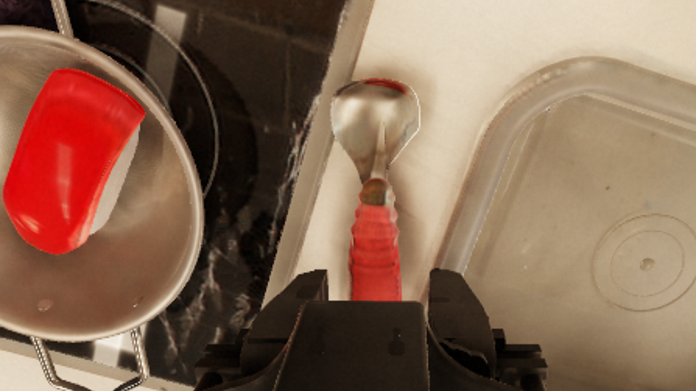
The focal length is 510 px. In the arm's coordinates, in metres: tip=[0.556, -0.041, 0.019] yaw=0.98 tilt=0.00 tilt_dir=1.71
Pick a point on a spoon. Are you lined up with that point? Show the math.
Spoon: at (374, 116)
Spot straight below the gripper: (379, 282)
Error right in the image ≈ -0.001 m
Error up in the image ≈ 0.064 m
Image right, in the arm's axes = (cos(yaw), sin(yaw)) = (cos(0.98), sin(0.98)) = (0.557, 0.830)
Image up, in the arm's axes = (-sin(yaw), cos(yaw)) = (-0.830, 0.557)
Move = error right × image right + error up × image up = -0.001 × (0.557, 0.830) + 0.064 × (-0.830, 0.557) = (-0.054, 0.035) m
New position = tip + move = (0.556, -0.041) + (-0.054, 0.035) = (0.502, -0.006) m
Length of the move = √((-0.054)² + 0.035²) = 0.064 m
Lined up (within 0.02 m)? 0.064 ≥ 0.02, so no
